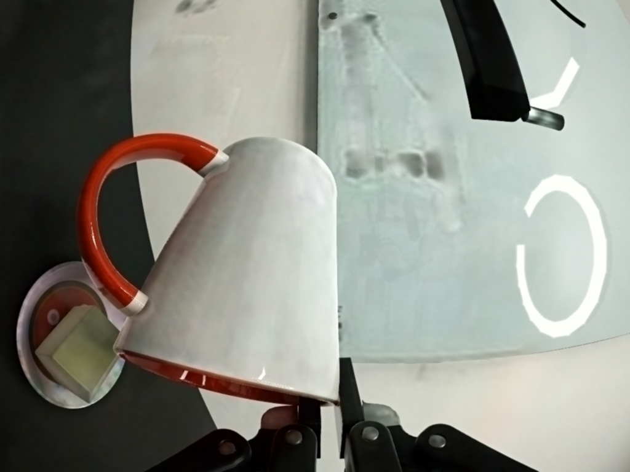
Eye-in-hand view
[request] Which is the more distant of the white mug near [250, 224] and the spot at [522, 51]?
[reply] The spot at [522, 51]
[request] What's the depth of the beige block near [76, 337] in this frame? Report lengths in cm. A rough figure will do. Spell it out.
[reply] Ten centimetres
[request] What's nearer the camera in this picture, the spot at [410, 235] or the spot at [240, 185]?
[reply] The spot at [240, 185]
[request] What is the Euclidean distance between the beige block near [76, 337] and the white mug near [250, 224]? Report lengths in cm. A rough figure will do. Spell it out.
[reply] Eleven centimetres
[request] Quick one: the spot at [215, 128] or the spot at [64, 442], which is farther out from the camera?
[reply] The spot at [215, 128]
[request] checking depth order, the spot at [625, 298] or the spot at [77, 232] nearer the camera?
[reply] The spot at [77, 232]
